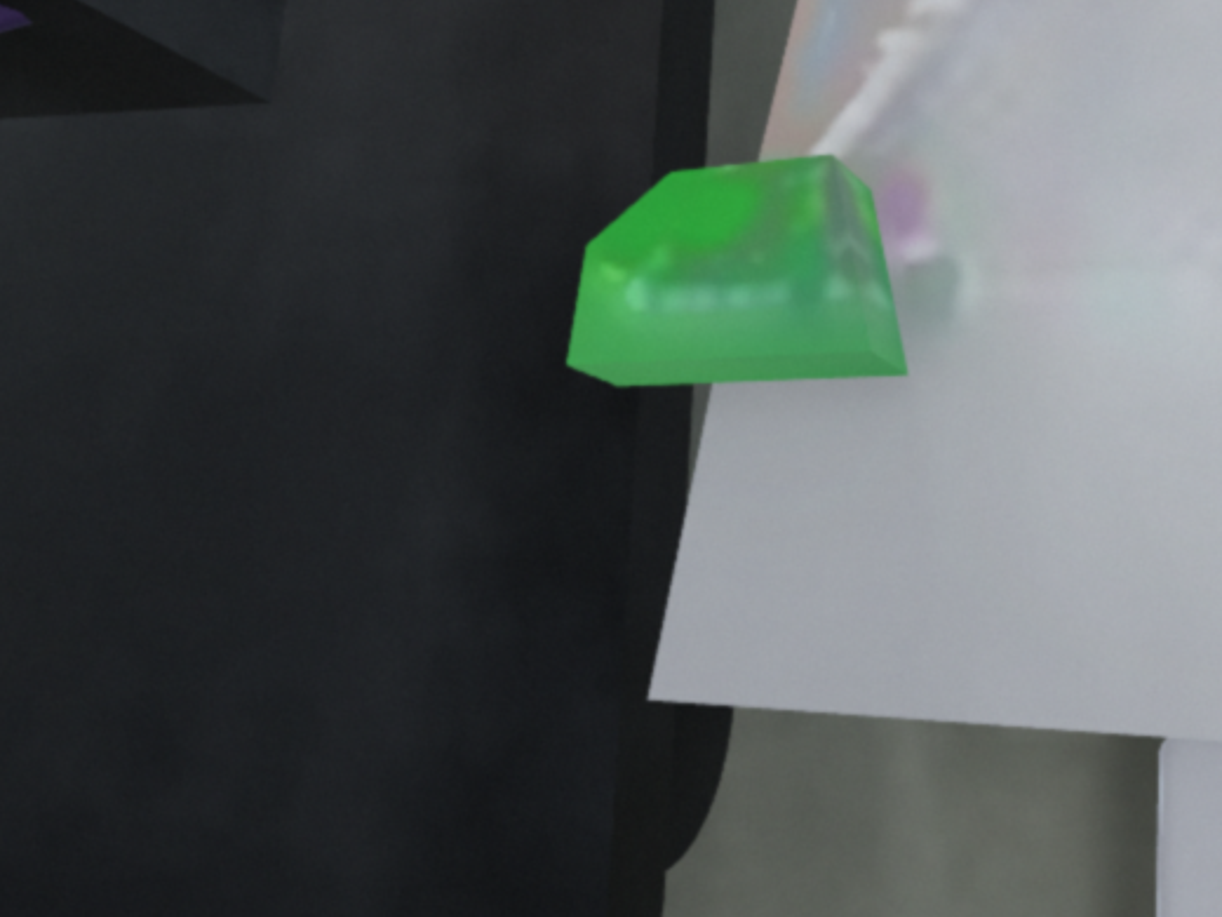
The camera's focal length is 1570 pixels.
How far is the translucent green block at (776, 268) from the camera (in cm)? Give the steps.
Physical span ≈ 6.4 cm
Edge pixels: (580, 276), (885, 264)
Apparent span = √((885 - 580)² + (276 - 264)²) = 305 px
Depth = focal length × physical span / apparent span = 1570 × 6.4 / 305 = 32.9 cm
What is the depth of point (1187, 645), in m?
0.29
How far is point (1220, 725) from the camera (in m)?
0.29
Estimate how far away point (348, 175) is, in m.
0.48
